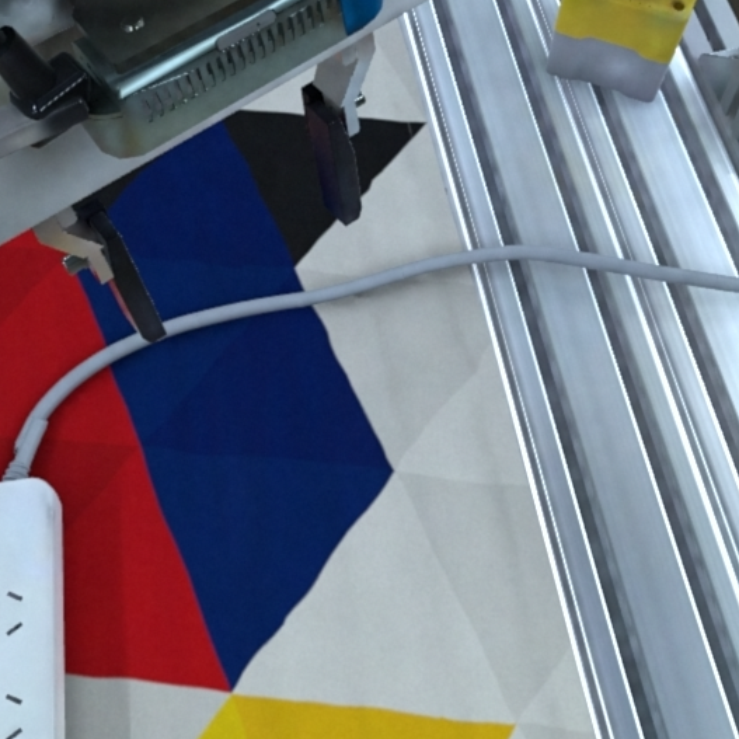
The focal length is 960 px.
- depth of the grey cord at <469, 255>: 504 millimetres
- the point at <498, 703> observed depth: 421 millimetres
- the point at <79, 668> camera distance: 427 millimetres
